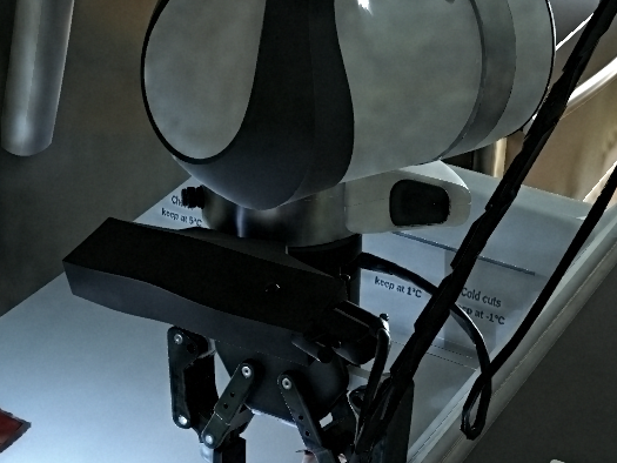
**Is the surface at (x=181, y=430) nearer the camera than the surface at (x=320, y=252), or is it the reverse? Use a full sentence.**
Of the surface at (x=181, y=430) and the surface at (x=320, y=252), the shallower in depth is the surface at (x=320, y=252).

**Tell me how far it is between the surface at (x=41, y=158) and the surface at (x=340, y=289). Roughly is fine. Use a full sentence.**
The segment joining the surface at (x=41, y=158) and the surface at (x=340, y=289) has a length of 17 centimetres.

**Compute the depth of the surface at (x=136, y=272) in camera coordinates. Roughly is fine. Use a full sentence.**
The camera is separated from the surface at (x=136, y=272) by 63 centimetres.

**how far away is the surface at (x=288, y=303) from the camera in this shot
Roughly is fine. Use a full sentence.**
Looking through the camera, the surface at (x=288, y=303) is about 59 centimetres away.

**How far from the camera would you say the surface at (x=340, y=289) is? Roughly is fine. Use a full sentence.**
The scene depth at the surface at (x=340, y=289) is 59 centimetres.

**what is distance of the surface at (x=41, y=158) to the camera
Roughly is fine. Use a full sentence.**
In camera coordinates, the surface at (x=41, y=158) has a depth of 66 centimetres.

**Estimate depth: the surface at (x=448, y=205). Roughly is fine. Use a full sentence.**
The camera's distance to the surface at (x=448, y=205) comes out to 67 centimetres.

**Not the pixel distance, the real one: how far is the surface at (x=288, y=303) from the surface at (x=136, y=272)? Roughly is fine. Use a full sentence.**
The segment joining the surface at (x=288, y=303) and the surface at (x=136, y=272) has a length of 8 centimetres.

